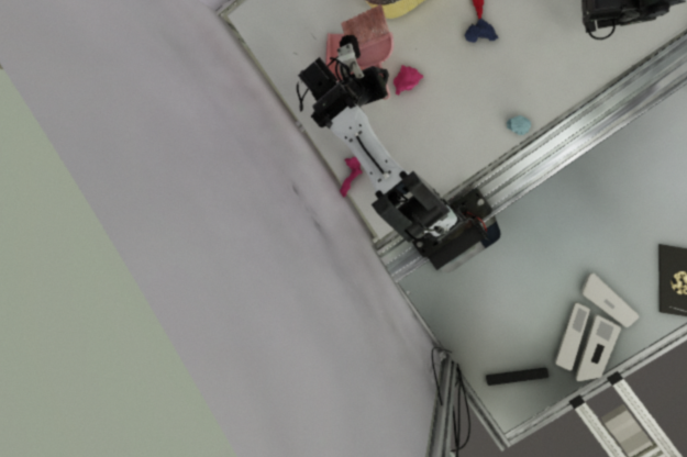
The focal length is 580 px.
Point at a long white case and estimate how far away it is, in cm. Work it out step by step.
Pixel: (566, 359)
Edge pixels: (562, 366), (583, 304)
Size in pixels = √((583 - 562)² + (366 - 304)²) = 65 px
Actual size ≈ 15.2 cm
Depth = focal length × actual size / size in pixels = 580 × 15.2 / 65 = 135.6 cm
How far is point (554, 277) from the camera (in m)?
1.34
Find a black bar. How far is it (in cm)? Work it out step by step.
Pixel: (498, 378)
Edge pixels: (486, 380), (548, 372)
Size in pixels = √((548 - 486)² + (380 - 372)²) = 63 px
Actual size ≈ 14.3 cm
Depth = focal length × actual size / size in pixels = 580 × 14.3 / 63 = 131.7 cm
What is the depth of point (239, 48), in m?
1.49
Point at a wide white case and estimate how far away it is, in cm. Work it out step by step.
Pixel: (600, 342)
Edge pixels: (589, 378), (608, 319)
Size in pixels = √((608 - 589)² + (378 - 319)²) = 62 px
Actual size ≈ 14.2 cm
Depth = focal length × actual size / size in pixels = 580 × 14.2 / 62 = 132.8 cm
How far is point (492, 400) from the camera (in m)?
1.38
